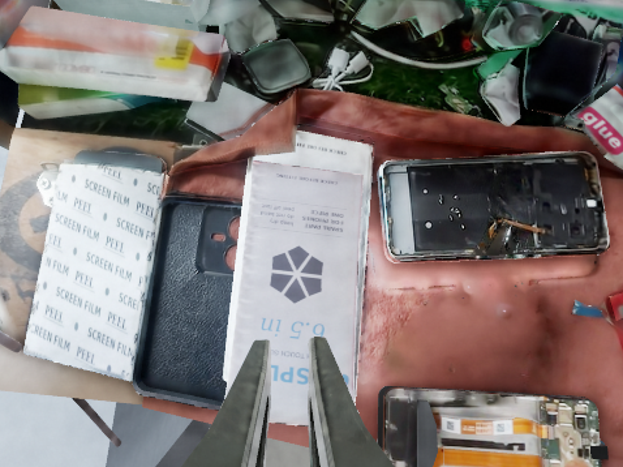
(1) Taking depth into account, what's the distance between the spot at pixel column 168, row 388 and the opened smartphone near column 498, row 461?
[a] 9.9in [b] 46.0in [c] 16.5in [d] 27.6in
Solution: a
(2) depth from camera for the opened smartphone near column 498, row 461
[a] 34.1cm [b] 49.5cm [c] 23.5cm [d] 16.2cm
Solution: c
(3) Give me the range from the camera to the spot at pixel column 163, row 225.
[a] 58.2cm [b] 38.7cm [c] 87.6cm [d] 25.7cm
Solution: d
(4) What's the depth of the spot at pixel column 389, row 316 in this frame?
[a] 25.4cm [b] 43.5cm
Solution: a
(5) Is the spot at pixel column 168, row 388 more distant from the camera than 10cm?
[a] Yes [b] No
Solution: a
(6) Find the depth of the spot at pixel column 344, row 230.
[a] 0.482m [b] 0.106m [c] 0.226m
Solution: c
